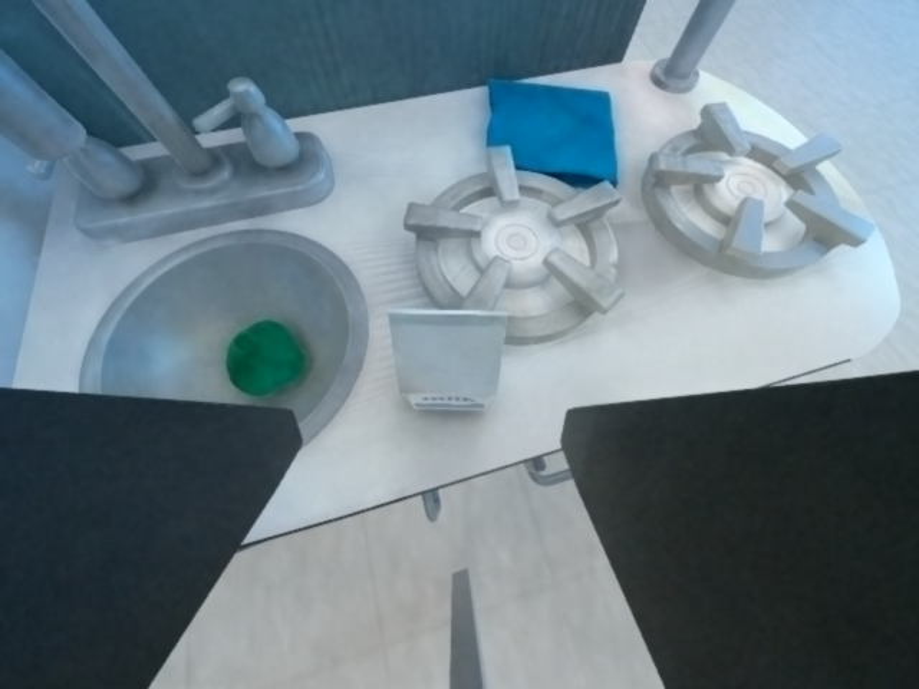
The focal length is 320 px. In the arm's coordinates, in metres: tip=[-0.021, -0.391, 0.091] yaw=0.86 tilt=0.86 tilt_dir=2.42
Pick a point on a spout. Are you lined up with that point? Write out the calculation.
Spout: pixel (72, 16)
Going straight down, the gripper lands at: (442, 445)
Error right in the picture ≈ -0.159 m
Error up in the picture ≈ 0.169 m
Picture right, in the arm's axes = (cos(yaw), sin(yaw)) = (cos(0.86), sin(0.86)) = (0.652, 0.758)
Picture up, in the arm's axes = (-sin(yaw), cos(yaw)) = (-0.758, 0.652)
Move = error right × picture right + error up × picture up = -0.159 × (0.652, 0.758) + 0.169 × (-0.758, 0.652) = (-0.232, -0.010) m
Target = tip + move = (-0.021, -0.391) + (-0.232, -0.010) = (-0.253, -0.401) m
Length of the move = √((-0.232)² + (-0.010)²) = 0.232 m
Lined up (within 0.02 m)? 0.232 ≥ 0.02, so no
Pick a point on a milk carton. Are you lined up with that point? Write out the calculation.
Milk carton: pixel (453, 349)
Going straight down, the gripper lands at: (442, 445)
Error right in the picture ≈ 0.005 m
Error up in the picture ≈ 0.028 m
Picture right, in the arm's axes = (cos(yaw), sin(yaw)) = (cos(0.86), sin(0.86)) = (0.652, 0.758)
Picture up, in the arm's axes = (-sin(yaw), cos(yaw)) = (-0.758, 0.652)
Move = error right × picture right + error up × picture up = 0.005 × (0.652, 0.758) + 0.028 × (-0.758, 0.652) = (-0.018, 0.022) m
Target = tip + move = (-0.021, -0.391) + (-0.018, 0.022) = (-0.039, -0.369) m
Length of the move = √((-0.018)² + 0.022²) = 0.028 m
Lined up (within 0.02 m)? 0.028 ≥ 0.02, so no
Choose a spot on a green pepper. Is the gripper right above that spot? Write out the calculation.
Green pepper: pixel (262, 349)
Going straight down, the gripper lands at: (442, 445)
Error right in the picture ≈ -0.124 m
Error up in the picture ≈ 0.063 m
Picture right, in the arm's axes = (cos(yaw), sin(yaw)) = (cos(0.86), sin(0.86)) = (0.652, 0.758)
Picture up, in the arm's axes = (-sin(yaw), cos(yaw)) = (-0.758, 0.652)
Move = error right × picture right + error up × picture up = -0.124 × (0.652, 0.758) + 0.063 × (-0.758, 0.652) = (-0.129, -0.053) m
Target = tip + move = (-0.021, -0.391) + (-0.129, -0.053) = (-0.150, -0.444) m
Length of the move = √((-0.129)² + (-0.053)²) = 0.139 m
Lined up (within 0.02 m)? 0.139 ≥ 0.02, so no
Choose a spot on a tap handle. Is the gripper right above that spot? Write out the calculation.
Tap handle: pixel (272, 148)
Going straight down, the gripper lands at: (442, 445)
Error right in the picture ≈ -0.111 m
Error up in the picture ≈ 0.176 m
Picture right, in the arm's axes = (cos(yaw), sin(yaw)) = (cos(0.86), sin(0.86)) = (0.652, 0.758)
Picture up, in the arm's axes = (-sin(yaw), cos(yaw)) = (-0.758, 0.652)
Move = error right × picture right + error up × picture up = -0.111 × (0.652, 0.758) + 0.176 × (-0.758, 0.652) = (-0.206, 0.031) m
Target = tip + move = (-0.021, -0.391) + (-0.206, 0.031) = (-0.227, -0.360) m
Length of the move = √((-0.206)² + 0.031²) = 0.208 m
Lined up (within 0.02 m)? 0.208 ≥ 0.02, so no
